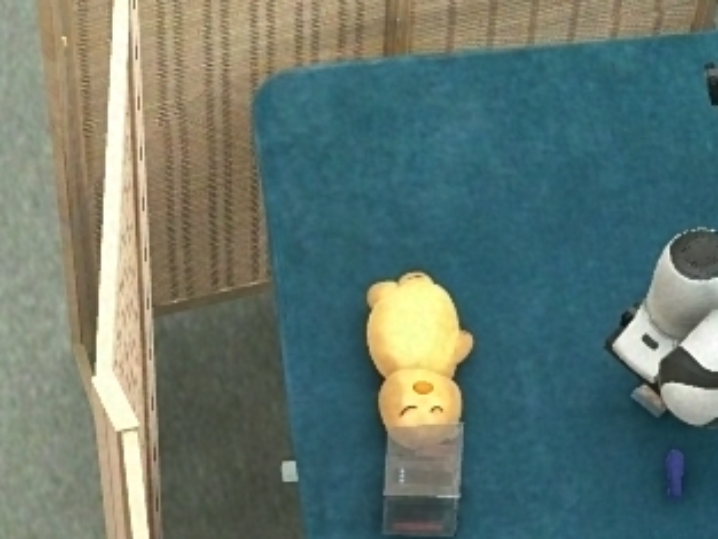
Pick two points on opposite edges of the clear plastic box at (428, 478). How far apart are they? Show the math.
Physical size ≈ 8.5 cm
Opposite edges: (385, 476), (460, 480)
Size in pixels = √((460 - 385)² + (480 - 476)²) = 75 px
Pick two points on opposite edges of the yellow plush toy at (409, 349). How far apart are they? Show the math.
Physical size ≈ 12.2 cm
Opposite edges: (369, 352), (472, 345)
Size in pixels = √((472 - 369)² + (352 - 345)²) = 103 px
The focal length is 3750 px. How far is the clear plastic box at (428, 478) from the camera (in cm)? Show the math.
Distance from the camera = focal length · physical size / size in pixels = 3750 · 8.5 / 75 = 425.0 cm
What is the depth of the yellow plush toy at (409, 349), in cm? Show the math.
Distance from the camera = focal length · physical size / size in pixels = 3750 · 12.2 / 103 = 444.2 cm
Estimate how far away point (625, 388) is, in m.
4.46
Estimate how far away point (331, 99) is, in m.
4.58
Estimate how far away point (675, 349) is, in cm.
415.7
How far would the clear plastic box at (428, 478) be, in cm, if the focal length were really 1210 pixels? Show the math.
Distance from the camera = focal length · physical size / size in pixels = 1210 · 8.5 / 75 = 137.1 cm
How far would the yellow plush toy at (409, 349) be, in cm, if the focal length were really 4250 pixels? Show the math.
Distance from the camera = focal length · physical size / size in pixels = 4250 · 12.2 / 103 = 503.4 cm
